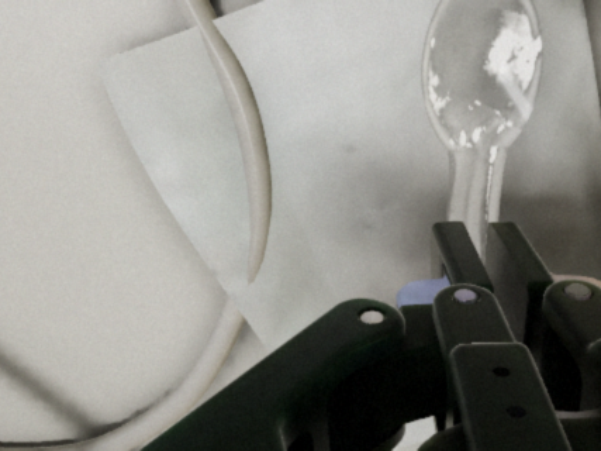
real distance the clear plastic spoon at x=484, y=59 to the spot at pixel x=179, y=444 (meters): 0.107
spatial distance the spot at pixel x=221, y=340 to the spot at pixel x=238, y=419 (meters): 0.110
closer: the clear plastic spoon at x=484, y=59 or the spot at pixel x=179, y=444: spot at pixel x=179, y=444
depth offset the spot at pixel x=221, y=340 relative to the spot at pixel x=238, y=419 (meters): 0.109
the spot at pixel x=7, y=268 depth estimate (meters): 0.209
the spot at pixel x=9, y=216 observed depth (meters): 0.202
